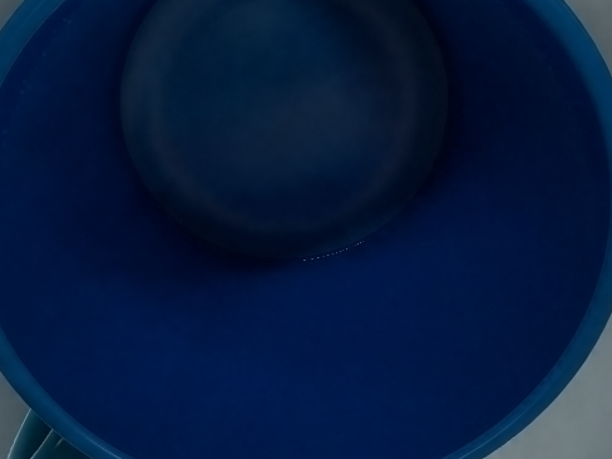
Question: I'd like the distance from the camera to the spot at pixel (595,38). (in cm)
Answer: 12.1 cm

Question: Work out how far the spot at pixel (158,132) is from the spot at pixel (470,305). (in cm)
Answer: 4.2 cm

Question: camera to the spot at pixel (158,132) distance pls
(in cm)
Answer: 12.0 cm

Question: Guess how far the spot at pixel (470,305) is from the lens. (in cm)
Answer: 10.8 cm

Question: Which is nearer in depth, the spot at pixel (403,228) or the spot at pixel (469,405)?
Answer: the spot at pixel (469,405)

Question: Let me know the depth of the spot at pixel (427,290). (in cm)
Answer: 11.5 cm

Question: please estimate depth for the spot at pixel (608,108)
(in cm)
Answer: 8.1 cm

